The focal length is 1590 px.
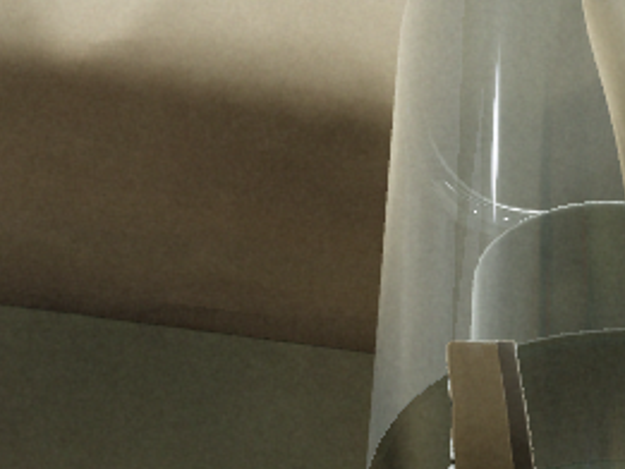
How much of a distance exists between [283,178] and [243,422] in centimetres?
8.8

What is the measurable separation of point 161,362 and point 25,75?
119 millimetres

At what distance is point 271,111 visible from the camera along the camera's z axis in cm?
41.0

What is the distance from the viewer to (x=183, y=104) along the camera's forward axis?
41.0cm

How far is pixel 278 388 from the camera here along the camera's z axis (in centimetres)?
49.1

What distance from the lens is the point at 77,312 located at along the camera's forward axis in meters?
0.494

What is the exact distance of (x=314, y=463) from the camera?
1.572 feet

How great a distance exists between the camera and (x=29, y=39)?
0.393 meters

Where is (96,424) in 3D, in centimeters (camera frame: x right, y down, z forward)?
(-6.3, 5.6, 47.4)

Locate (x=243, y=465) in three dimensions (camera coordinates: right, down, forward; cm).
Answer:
(-2.0, 6.8, 47.5)

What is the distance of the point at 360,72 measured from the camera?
15.60 inches

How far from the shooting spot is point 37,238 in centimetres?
46.2

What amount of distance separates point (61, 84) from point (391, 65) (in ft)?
0.276

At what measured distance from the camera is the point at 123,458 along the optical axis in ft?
1.539

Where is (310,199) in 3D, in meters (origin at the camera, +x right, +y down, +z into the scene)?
(-0.001, -0.010, 0.441)
